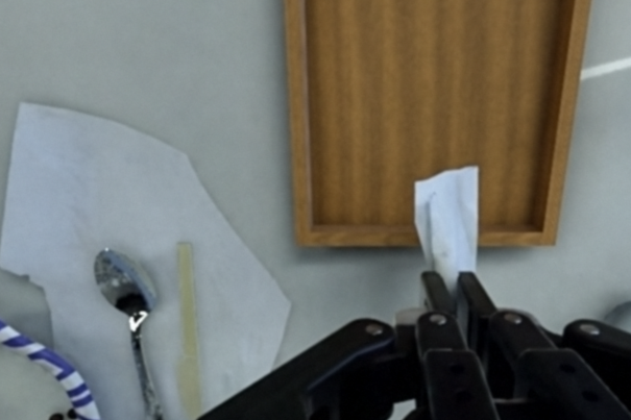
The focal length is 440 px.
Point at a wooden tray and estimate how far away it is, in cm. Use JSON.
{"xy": [463, 22], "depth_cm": 23.2}
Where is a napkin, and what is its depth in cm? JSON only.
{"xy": [446, 204], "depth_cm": 18.2}
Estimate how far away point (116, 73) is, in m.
0.248
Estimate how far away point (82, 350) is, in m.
0.304
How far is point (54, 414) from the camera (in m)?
0.314
